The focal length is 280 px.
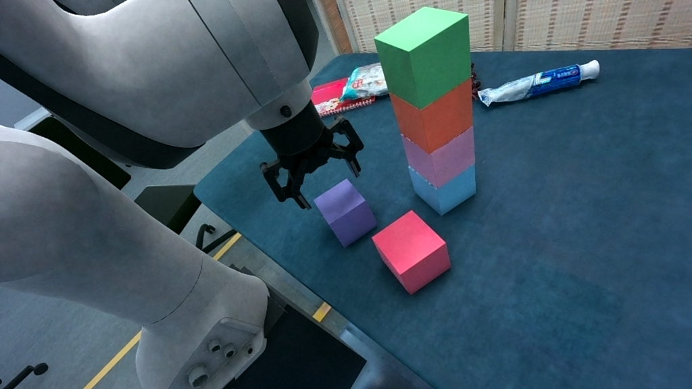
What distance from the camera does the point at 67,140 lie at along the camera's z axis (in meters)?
1.241

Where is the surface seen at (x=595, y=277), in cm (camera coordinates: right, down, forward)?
(29.5, 9.8, 33.5)

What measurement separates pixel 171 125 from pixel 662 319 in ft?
1.591

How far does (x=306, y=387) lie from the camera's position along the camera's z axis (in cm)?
57.8

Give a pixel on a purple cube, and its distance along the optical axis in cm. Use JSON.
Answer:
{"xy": [340, 208], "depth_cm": 45.5}

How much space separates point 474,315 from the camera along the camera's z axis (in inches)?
13.95

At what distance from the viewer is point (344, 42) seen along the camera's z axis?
1108 millimetres

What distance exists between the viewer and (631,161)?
0.407 metres

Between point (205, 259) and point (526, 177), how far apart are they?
49.7 cm

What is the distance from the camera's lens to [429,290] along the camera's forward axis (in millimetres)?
393

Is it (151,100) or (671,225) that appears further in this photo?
(671,225)

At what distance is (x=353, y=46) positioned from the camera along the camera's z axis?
1.013 metres

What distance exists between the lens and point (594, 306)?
318 millimetres

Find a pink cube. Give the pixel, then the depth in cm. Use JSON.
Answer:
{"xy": [419, 245], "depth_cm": 36.5}

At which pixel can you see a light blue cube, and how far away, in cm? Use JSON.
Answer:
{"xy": [467, 185], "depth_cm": 44.4}

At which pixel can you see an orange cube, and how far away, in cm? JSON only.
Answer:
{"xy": [449, 123], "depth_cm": 35.2}

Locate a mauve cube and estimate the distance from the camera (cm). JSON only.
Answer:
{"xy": [443, 162], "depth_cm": 38.7}

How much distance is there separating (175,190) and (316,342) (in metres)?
1.169

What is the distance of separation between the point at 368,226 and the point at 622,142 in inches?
16.08

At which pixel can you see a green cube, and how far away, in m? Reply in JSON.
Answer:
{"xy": [414, 65], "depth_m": 0.284}

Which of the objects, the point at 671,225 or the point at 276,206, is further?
the point at 276,206

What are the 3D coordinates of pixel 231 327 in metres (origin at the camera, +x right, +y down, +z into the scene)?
(-0.159, 0.184, 0.392)

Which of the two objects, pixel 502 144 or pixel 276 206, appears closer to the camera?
pixel 502 144
